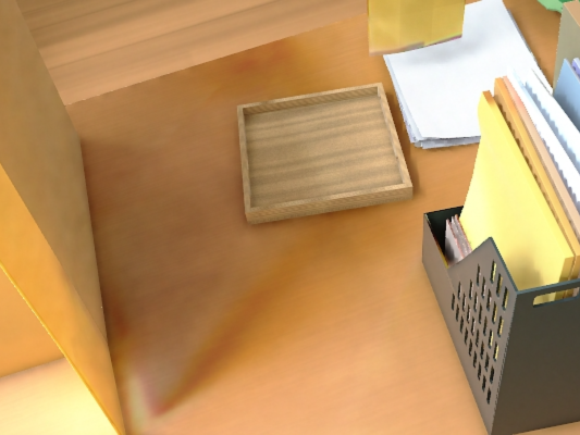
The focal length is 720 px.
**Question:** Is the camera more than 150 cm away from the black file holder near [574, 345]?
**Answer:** Nope.

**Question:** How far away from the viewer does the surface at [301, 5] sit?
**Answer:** Approx. 271.3 cm.

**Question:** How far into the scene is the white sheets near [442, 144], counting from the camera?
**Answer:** Approx. 104.8 cm.

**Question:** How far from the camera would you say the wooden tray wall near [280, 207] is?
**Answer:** Approx. 98.4 cm.

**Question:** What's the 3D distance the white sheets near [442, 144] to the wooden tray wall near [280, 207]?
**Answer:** Approx. 26.0 cm.

